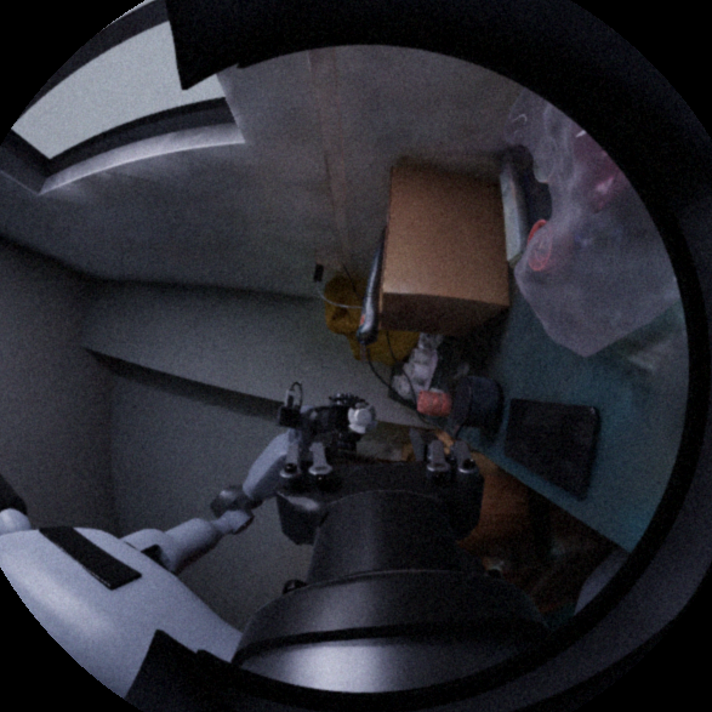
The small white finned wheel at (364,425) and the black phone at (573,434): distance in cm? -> About 25.5 cm, straight-line.
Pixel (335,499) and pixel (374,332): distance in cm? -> About 39.5 cm, straight-line.
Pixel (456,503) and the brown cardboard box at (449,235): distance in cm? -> About 37.6 cm, straight-line.
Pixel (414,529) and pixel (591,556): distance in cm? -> About 93.1 cm, straight-line.
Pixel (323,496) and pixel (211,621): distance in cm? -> About 30.4 cm, straight-line.
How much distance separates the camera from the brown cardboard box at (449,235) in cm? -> About 37.6 cm.
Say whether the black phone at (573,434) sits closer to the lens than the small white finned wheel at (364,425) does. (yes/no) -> yes
